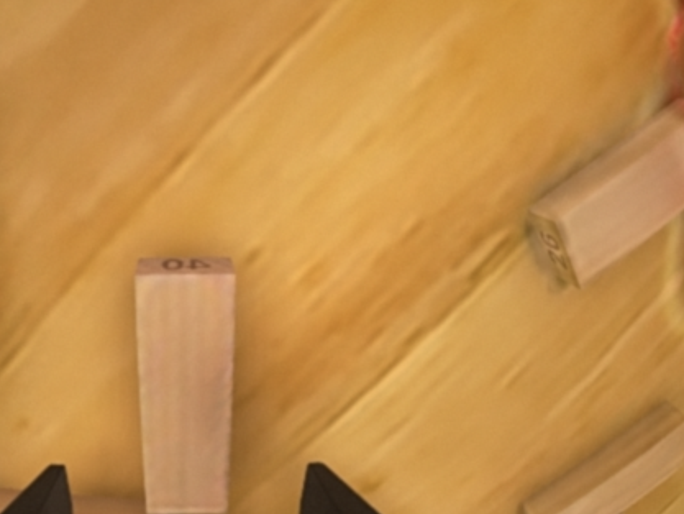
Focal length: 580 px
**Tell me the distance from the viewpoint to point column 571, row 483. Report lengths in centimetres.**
17.8 cm or so.

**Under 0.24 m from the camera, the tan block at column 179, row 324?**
Yes.

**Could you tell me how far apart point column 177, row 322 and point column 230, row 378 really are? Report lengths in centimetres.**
That's roughly 1.8 cm.

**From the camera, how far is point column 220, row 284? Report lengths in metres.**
Maybe 0.121 m.

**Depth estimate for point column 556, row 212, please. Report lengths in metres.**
Around 0.141 m.

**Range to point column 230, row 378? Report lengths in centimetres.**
Depth: 12.8 cm.

